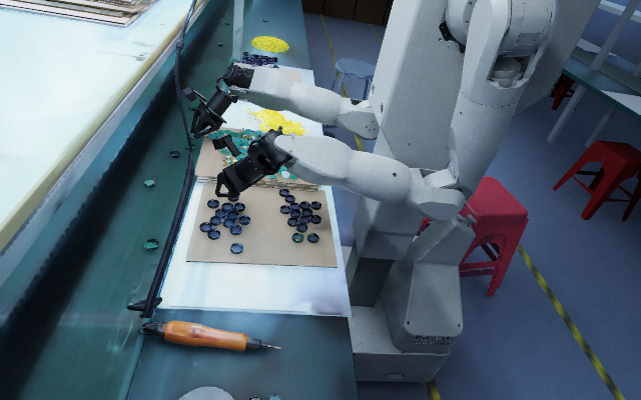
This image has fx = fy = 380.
- Compute the depth difference, the spot at (96, 175) minus the white board at (229, 288). I need it in inches.
- About 9.0 inches
- Report the point-to-point distance between the spot at (264, 249) and the white board at (229, 288). I need it in inches.
- About 5.4 inches
- The spot at (480, 386) is it farther from camera than the cardboard sheet at (274, 239)? (Y/N)
- Y
- If you measured straight from the orange electric screwdriver at (190, 335) to the cardboard sheet at (274, 239) with a ruler, what would you get (inches)?
- About 12.8 inches
- Range to the spot at (264, 249) (inches)?
- About 36.4 inches
- need distance the spot at (246, 147) to the spot at (261, 101)
I need it in inches.
- About 6.0 inches
- How far is the orange electric screwdriver at (190, 335) from me, looking through this camera (inches)?
- About 27.2 inches
